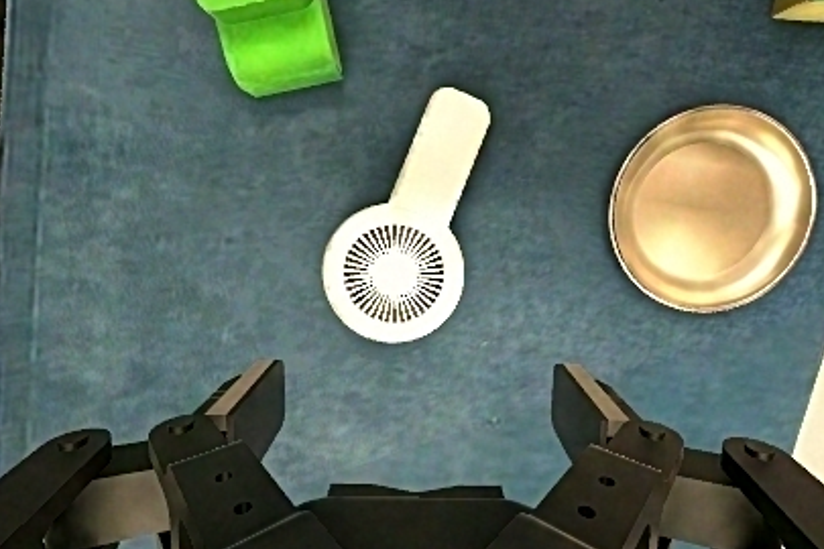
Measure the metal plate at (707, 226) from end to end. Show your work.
Actual size ≈ 13.9 cm
Endpoints: (636, 284), (789, 132)
Size in the image = √((789 − 636)² + (284 − 132)²) = 216 px
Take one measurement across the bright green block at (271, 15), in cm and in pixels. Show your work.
Actual size ≈ 6.5 cm
Endpoints: (217, 27), (327, 3)
Size in the image = √((327 − 217)² + (27 − 3)²) = 113 px
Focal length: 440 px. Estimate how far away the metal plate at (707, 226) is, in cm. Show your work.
Distance from the camera = focal length × actual size ÷ size in the image = 440 × 13.9 ÷ 216 = 28.3 cm
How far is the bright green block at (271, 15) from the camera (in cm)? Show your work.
Distance from the camera = focal length × actual size ÷ size in the image = 440 × 6.5 ÷ 113 = 25.3 cm
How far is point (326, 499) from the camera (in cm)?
7.5
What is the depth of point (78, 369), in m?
0.326
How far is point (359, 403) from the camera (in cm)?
33.0
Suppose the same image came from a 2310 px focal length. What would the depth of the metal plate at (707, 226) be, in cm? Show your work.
Distance from the camera = focal length × actual size ÷ size in the image = 2310 × 13.9 ÷ 216 = 148.7 cm
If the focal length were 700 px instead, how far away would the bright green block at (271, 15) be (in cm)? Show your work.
Distance from the camera = focal length × actual size ÷ size in the image = 700 × 6.5 ÷ 113 = 40.3 cm
